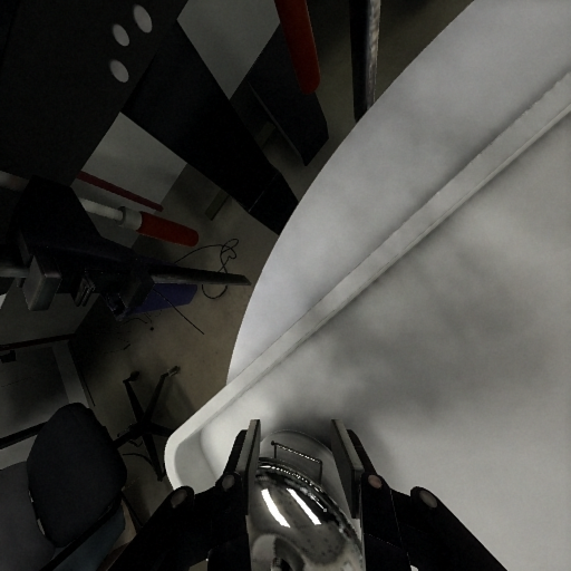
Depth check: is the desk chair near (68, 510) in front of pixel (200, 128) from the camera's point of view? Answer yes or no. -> no
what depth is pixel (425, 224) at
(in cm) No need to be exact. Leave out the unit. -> 9
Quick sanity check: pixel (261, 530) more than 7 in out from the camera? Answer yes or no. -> no
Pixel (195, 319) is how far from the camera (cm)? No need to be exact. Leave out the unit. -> 117
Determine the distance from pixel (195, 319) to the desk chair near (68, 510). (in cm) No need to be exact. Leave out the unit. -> 98
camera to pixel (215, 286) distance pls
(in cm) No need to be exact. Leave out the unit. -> 112
